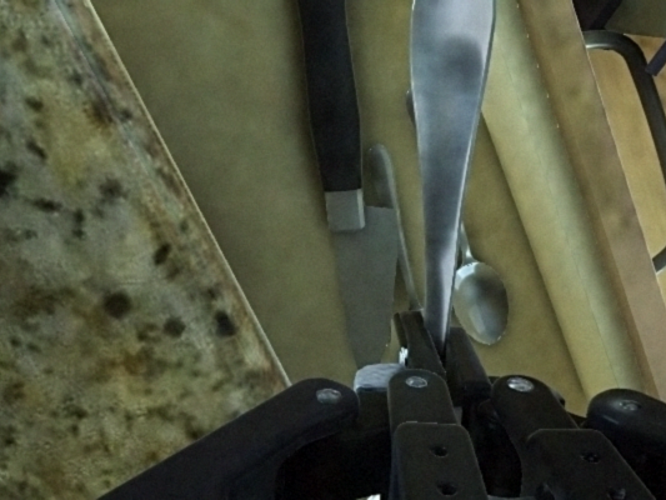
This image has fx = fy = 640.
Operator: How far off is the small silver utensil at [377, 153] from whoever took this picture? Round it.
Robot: 36 cm
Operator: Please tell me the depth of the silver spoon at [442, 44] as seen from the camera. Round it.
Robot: 15 cm
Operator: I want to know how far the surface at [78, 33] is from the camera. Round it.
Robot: 20 cm
